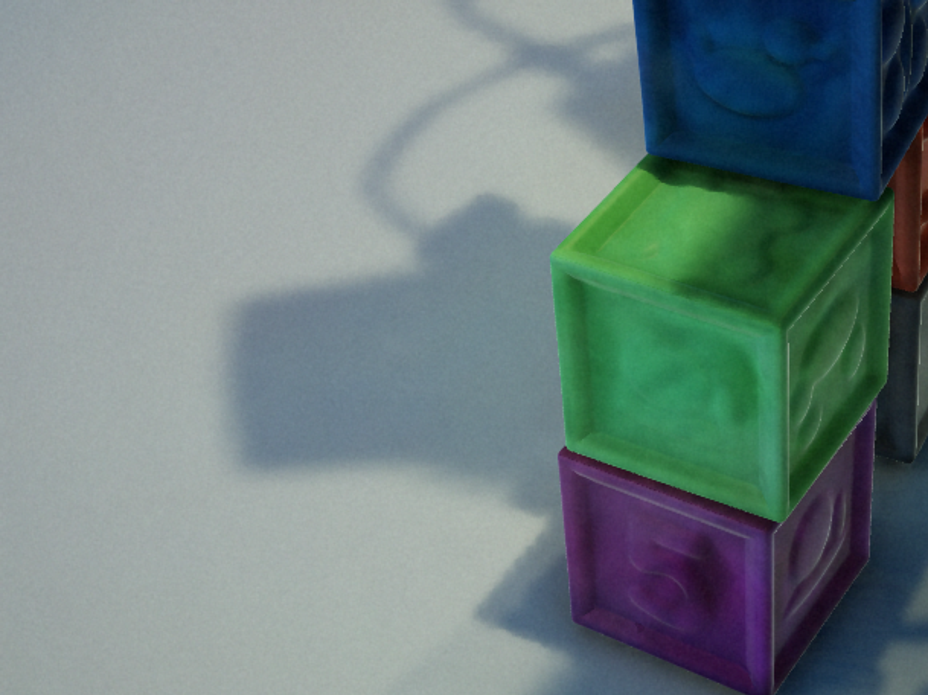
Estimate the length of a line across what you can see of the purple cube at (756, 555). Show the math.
True span ≈ 7.4 cm
Edges: (568, 572), (869, 546)
Span in the image = √((869 − 568)² + (572 − 546)²) = 302 px
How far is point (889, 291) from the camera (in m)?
0.500
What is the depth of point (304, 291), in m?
0.648
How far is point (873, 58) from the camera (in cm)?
45.7
